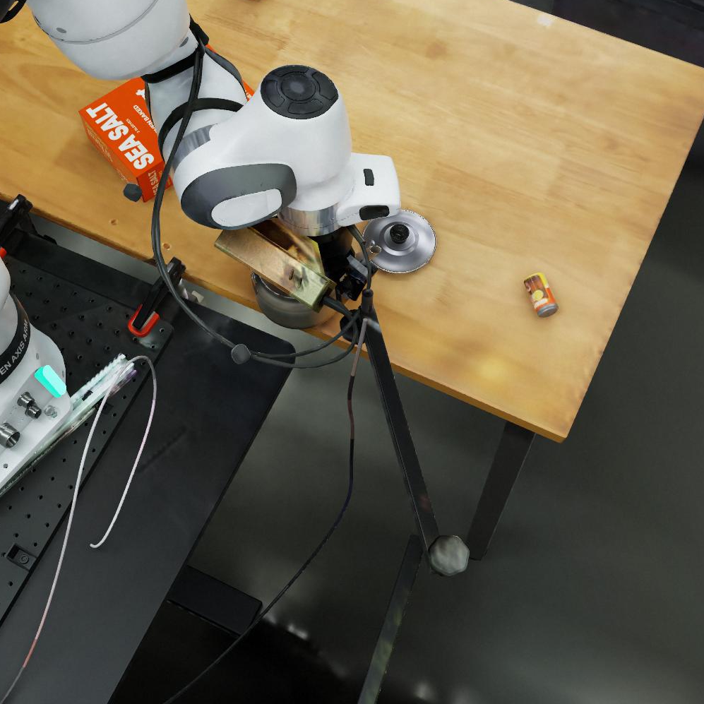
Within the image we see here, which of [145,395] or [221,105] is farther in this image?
[145,395]

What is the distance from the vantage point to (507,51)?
152.9 cm

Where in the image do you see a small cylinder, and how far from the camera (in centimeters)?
(542,291), 133.5 centimeters

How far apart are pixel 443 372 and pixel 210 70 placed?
47.5 cm

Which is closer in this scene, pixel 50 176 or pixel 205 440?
pixel 205 440

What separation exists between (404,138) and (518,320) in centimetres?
30.6

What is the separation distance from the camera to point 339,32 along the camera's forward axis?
1545 millimetres

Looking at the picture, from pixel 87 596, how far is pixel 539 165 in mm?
790

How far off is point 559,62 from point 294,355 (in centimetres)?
72.2

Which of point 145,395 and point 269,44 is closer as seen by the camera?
point 145,395

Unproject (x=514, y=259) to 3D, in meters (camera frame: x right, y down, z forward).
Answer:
(0.206, -0.117, 1.385)

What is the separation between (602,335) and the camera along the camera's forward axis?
1339 mm

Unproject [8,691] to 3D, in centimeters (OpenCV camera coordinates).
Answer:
(-36.6, 36.2, 114.6)

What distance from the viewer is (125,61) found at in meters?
0.820

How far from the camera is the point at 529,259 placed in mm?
1385

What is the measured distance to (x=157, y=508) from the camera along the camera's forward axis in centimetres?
124.7

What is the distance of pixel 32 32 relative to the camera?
154.8 cm

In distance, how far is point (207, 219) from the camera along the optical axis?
1022mm
